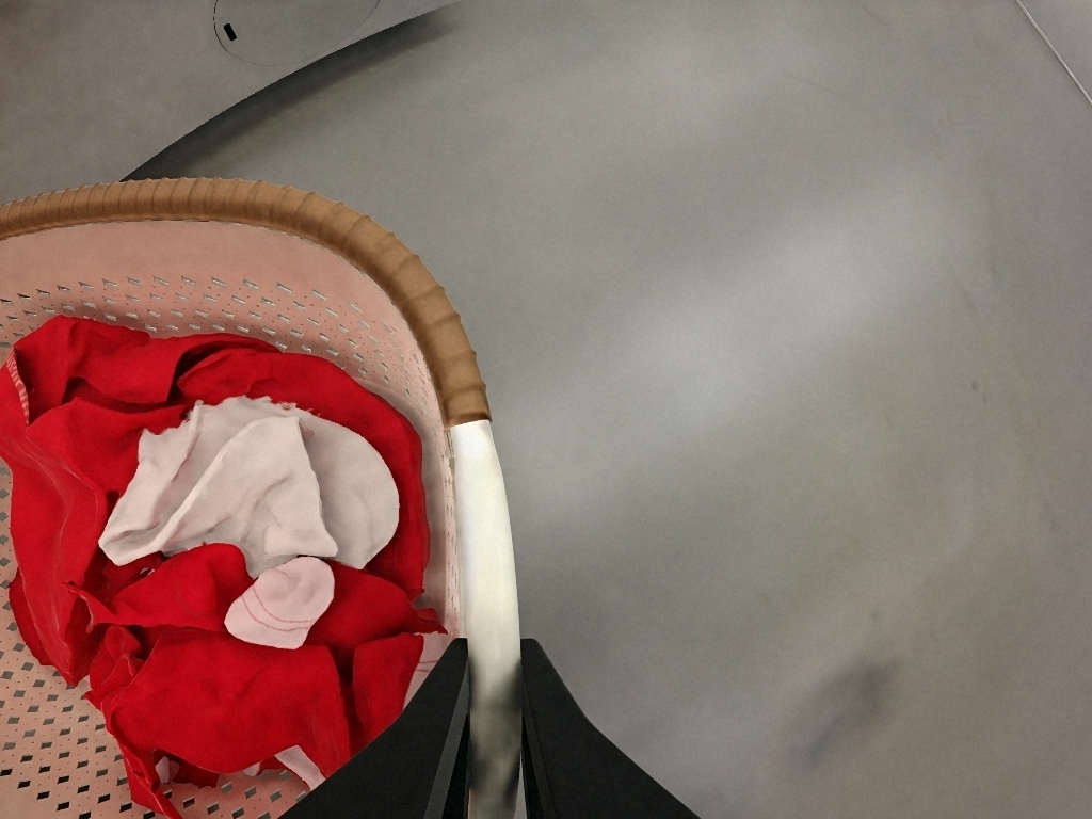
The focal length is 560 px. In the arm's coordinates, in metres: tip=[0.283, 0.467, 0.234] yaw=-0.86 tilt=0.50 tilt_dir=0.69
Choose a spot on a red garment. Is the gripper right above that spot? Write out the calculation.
Red garment: at (273, 640)
Where the gripper would land: (496, 553)
Error right in the image: about -0.077 m
Error up in the image: about -0.020 m
Image right, in the arm's axes = (cos(yaw), sin(yaw)) = (cos(-0.86), sin(-0.86)) = (0.652, -0.758)
Image up, in the arm's axes = (-sin(yaw), cos(yaw)) = (0.758, 0.652)
Move = error right * image right + error up * image up = -0.077 * (0.652, -0.758) + (-0.020) * (0.758, 0.652) = (-0.065, 0.045) m
New position = tip + move = (0.283, 0.467) + (-0.065, 0.045) = (0.218, 0.512) m
Distance to move = sqrt((-0.065)^2 + 0.045^2) = 0.079 m
Lined up (within 0.02 m)? 0.079 >= 0.02, so no
